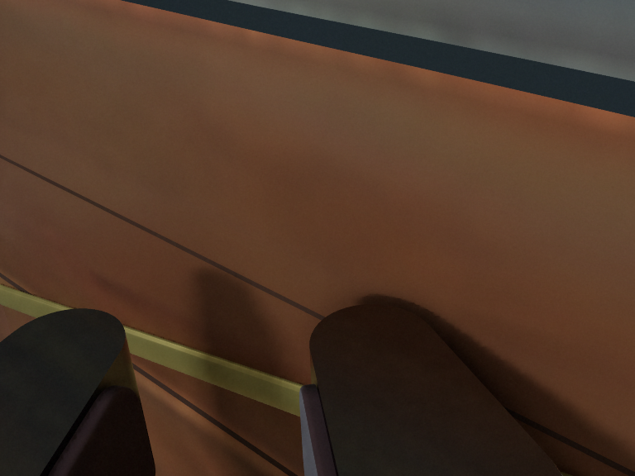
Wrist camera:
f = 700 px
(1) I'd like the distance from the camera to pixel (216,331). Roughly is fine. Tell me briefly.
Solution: From the viewpoint of this photo, pixel (216,331) is 17 cm away.
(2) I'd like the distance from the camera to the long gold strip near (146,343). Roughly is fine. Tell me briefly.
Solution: From the viewpoint of this photo, the long gold strip near (146,343) is 20 cm away.
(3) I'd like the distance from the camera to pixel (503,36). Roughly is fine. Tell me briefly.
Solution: From the viewpoint of this photo, pixel (503,36) is 10 cm away.
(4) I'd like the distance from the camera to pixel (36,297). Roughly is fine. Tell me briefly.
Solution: From the viewpoint of this photo, pixel (36,297) is 24 cm away.
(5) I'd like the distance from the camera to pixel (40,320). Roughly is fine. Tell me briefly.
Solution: From the viewpoint of this photo, pixel (40,320) is 12 cm away.
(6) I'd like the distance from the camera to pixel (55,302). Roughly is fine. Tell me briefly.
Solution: From the viewpoint of this photo, pixel (55,302) is 23 cm away.
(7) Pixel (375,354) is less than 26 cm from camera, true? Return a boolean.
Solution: true
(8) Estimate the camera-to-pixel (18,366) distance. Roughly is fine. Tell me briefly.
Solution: Measured from the camera, pixel (18,366) is 11 cm away.
